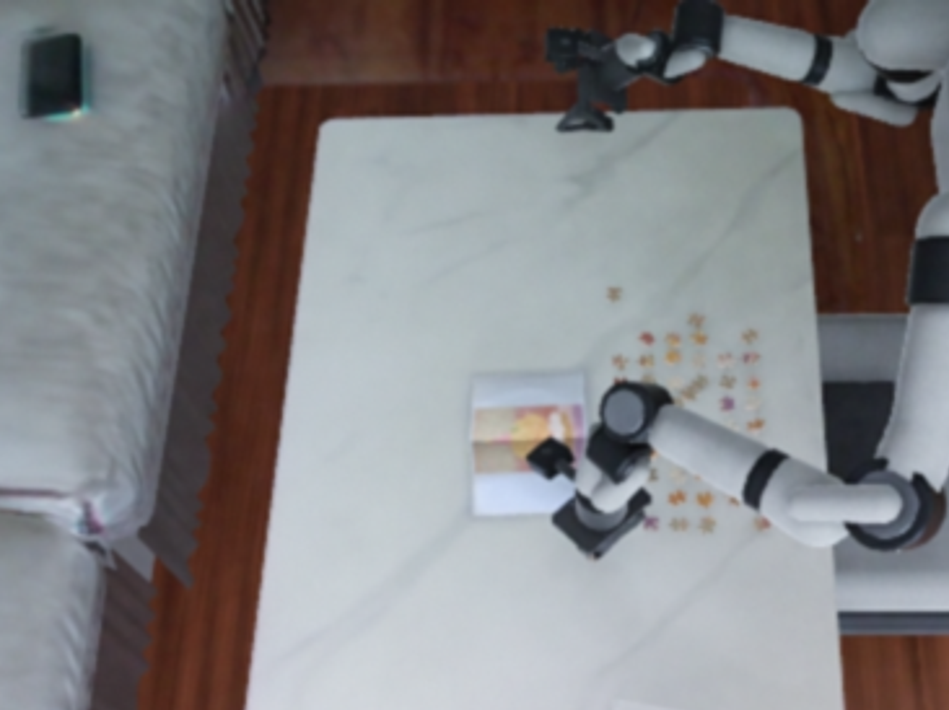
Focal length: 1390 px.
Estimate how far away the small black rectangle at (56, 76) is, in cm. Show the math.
Actual size ≈ 10.2 cm
Opposite edges: (18, 76), (82, 76)
Size in pixels = 82 − 18 = 64 px
Distance from the camera = focal length × actual size / size in pixels = 1390 × 10.2 / 64 = 221.5 cm
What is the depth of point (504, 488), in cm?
175.4
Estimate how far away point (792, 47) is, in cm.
174.8
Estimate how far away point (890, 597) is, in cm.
190.9
